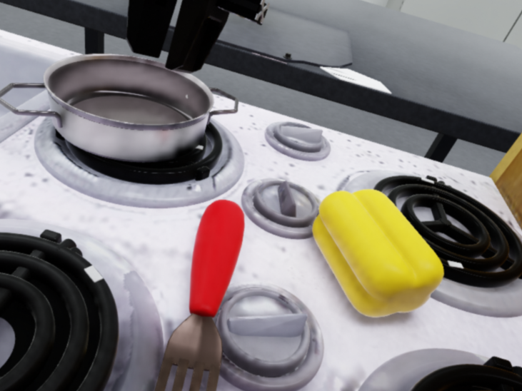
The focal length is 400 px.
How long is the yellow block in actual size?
0.070 m

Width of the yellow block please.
0.046 m

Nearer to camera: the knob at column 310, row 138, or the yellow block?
the yellow block

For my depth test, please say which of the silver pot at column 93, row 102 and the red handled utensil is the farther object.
the silver pot

